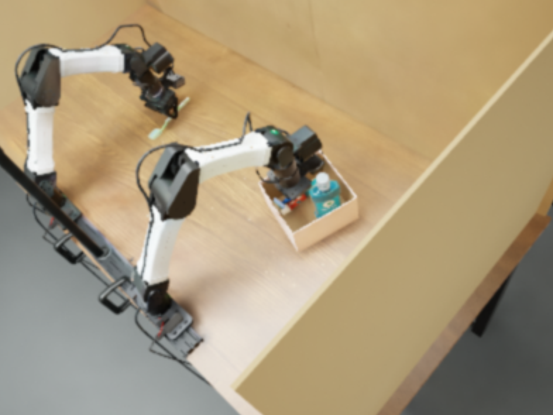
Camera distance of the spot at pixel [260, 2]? 4.7 ft
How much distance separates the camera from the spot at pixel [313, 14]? 4.3 ft
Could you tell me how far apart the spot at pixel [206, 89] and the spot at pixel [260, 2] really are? 1.2 ft
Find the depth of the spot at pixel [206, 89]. 5.5 ft
